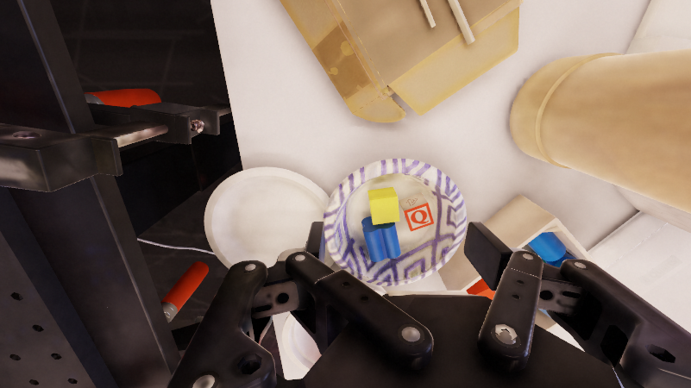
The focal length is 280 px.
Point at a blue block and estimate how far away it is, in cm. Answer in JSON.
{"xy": [389, 244], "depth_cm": 29.6}
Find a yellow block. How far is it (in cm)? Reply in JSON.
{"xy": [386, 205], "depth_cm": 28.3}
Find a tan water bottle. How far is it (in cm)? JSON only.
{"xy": [630, 121], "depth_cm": 16.3}
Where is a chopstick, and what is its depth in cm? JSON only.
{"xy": [455, 6], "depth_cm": 19.8}
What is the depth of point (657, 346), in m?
0.076
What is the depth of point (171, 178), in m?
0.339
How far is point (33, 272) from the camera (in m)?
0.156
